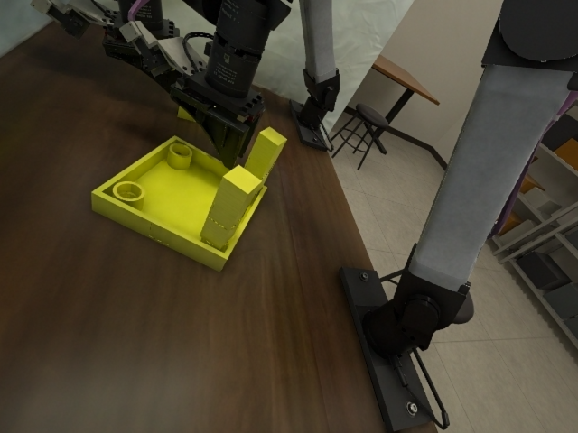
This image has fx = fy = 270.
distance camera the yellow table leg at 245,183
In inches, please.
10.7 in
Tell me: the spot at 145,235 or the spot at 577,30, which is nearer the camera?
The spot at 577,30
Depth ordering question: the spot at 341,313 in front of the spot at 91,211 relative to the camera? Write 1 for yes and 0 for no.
0
